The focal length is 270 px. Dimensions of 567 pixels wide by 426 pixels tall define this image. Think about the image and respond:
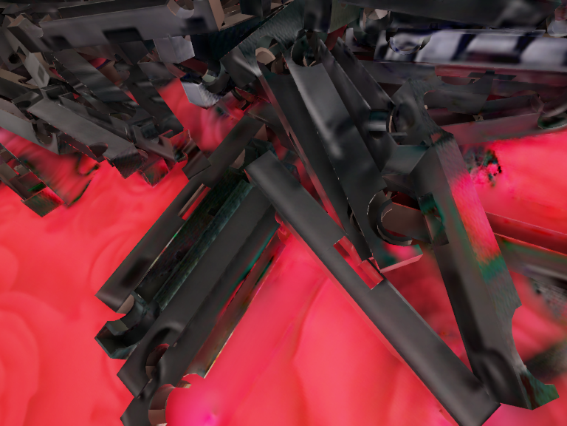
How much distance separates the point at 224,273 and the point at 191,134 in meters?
0.181

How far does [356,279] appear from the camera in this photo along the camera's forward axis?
16.5 centimetres

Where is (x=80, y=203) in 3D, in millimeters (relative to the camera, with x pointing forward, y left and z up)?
(294, 220, 10)

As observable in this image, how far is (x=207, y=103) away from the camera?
0.251 meters

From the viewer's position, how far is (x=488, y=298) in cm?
14.3

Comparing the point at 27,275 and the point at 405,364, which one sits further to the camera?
the point at 27,275

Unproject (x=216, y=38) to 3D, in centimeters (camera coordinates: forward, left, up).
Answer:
(25.2, 6.2, 16.2)

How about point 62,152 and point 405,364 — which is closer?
point 405,364

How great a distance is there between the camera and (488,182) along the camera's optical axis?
222 mm

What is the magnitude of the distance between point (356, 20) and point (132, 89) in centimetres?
24.0

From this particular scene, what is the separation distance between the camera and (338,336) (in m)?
0.192

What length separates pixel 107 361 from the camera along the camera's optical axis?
0.214m

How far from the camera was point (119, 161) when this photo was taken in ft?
0.789

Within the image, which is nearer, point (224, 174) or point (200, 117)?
point (224, 174)

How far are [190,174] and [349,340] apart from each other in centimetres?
18.5

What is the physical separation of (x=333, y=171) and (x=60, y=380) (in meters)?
0.266

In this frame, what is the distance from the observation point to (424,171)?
17.9 centimetres
